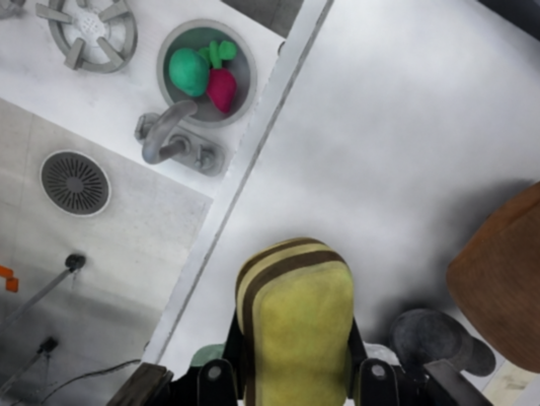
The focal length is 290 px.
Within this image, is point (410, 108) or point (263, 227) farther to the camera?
point (263, 227)

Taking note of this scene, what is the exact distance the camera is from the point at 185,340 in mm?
181

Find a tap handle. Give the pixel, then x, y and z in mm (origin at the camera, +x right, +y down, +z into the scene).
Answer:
[205, 162], at (-106, -66, 481)

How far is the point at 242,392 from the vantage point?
11.4 cm

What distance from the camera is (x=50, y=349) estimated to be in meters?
1.26

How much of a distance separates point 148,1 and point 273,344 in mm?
537

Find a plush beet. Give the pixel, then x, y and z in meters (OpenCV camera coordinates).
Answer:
(220, 84), at (-0.083, -0.199, 0.492)

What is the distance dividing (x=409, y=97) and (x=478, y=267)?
7.8cm

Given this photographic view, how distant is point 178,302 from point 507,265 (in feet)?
0.52

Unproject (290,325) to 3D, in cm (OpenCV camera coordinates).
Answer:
(0.7, 4.3, 10.2)

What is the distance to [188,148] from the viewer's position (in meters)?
0.51

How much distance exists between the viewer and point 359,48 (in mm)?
121

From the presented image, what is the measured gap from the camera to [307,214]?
148mm

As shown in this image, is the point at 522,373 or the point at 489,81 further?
the point at 522,373

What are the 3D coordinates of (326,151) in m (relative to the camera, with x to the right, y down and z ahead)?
(0.027, -0.025, 0.137)

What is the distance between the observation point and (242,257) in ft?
0.52

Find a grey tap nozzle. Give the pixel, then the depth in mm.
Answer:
(152, 148), 364 mm

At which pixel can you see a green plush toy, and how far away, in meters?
[190, 64], 0.459 meters

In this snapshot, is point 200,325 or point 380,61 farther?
point 200,325

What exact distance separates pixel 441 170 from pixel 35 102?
0.64 m

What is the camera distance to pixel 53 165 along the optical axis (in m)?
1.03
